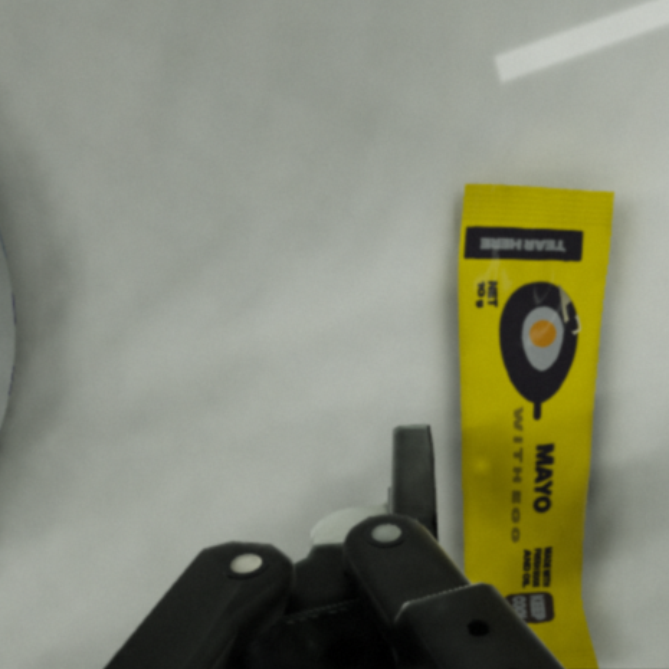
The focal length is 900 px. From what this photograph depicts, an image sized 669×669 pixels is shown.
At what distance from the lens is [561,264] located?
0.555ft

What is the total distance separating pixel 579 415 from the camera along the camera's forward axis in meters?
0.176

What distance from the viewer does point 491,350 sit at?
0.173 metres

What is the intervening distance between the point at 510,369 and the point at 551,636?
0.211 feet

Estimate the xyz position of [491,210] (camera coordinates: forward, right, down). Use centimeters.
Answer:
(16.9, 3.0, -2.3)

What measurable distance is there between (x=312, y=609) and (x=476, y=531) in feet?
0.251

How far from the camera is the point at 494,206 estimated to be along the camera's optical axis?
169 millimetres

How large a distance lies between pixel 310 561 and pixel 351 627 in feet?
0.041

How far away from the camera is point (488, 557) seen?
0.187 metres

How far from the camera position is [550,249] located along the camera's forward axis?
0.554ft

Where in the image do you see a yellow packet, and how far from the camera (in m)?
(556,322), 0.171 m

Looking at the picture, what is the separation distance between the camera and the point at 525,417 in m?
0.175

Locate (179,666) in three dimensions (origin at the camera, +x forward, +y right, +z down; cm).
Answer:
(9.8, -1.7, 3.6)

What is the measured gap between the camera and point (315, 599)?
0.387ft

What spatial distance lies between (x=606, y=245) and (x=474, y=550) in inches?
2.73
